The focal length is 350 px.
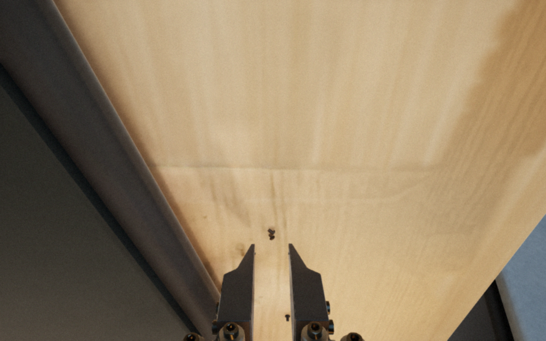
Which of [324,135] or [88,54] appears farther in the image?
[324,135]

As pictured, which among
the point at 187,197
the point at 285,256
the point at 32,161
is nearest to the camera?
the point at 32,161

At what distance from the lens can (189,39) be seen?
124mm

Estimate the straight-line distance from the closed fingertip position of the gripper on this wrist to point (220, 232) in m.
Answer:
0.031

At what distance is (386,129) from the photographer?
14.9 cm

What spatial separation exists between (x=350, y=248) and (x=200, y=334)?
0.356 feet

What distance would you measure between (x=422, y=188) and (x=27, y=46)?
0.167 m

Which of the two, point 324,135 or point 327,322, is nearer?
point 327,322

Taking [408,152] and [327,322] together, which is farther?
[408,152]

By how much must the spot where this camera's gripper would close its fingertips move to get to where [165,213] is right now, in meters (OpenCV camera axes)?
(-0.049, -0.021, -0.026)

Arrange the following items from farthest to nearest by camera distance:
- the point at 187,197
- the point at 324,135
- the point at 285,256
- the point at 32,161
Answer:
the point at 285,256, the point at 187,197, the point at 324,135, the point at 32,161

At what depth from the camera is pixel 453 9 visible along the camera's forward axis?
117 millimetres

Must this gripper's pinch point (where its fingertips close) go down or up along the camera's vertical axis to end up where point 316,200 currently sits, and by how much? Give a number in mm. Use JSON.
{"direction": "up", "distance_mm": 26}

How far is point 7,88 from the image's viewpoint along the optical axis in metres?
0.106

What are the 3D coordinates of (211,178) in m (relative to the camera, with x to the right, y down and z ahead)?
(-0.030, 0.004, 0.167)

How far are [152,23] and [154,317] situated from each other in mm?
153

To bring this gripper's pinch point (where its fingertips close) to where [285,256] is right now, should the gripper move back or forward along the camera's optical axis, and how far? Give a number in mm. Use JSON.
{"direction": "forward", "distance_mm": 22}

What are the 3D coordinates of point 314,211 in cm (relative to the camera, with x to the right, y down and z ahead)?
(2.2, 2.2, 18.2)

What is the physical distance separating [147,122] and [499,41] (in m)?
0.138

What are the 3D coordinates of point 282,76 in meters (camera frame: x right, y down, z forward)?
(0.004, -0.036, 0.133)

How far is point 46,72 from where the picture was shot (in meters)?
0.106

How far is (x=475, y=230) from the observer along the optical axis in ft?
0.629

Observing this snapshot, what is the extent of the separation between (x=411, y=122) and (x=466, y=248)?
3.97 inches

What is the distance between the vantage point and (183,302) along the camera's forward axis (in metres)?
0.194

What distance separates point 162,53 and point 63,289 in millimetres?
132

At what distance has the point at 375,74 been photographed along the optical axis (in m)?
0.133

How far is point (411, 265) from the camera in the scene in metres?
0.213
